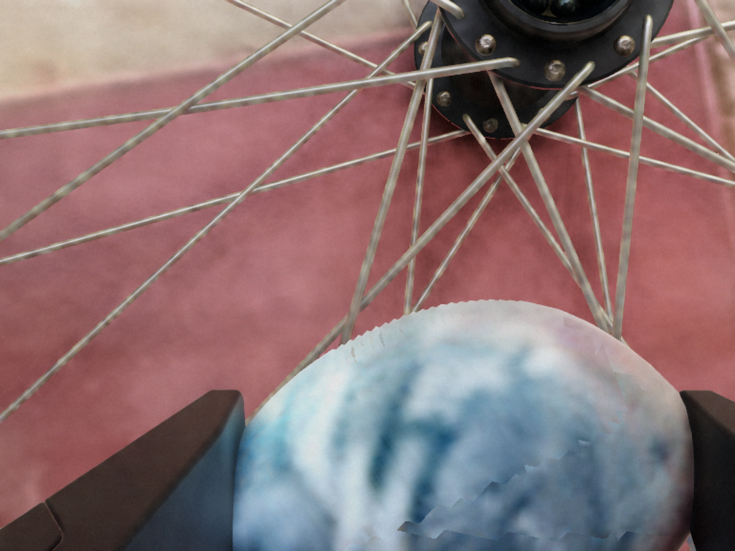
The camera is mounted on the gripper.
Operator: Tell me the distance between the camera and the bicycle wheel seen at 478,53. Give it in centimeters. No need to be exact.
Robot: The depth of the bicycle wheel seen at 478,53 is 15 cm.
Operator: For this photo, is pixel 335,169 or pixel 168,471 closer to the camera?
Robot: The nearer to the camera, of pixel 335,169 and pixel 168,471, is pixel 168,471.
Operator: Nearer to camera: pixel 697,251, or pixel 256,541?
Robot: When pixel 697,251 and pixel 256,541 are compared by distance to the camera, the closer is pixel 256,541.
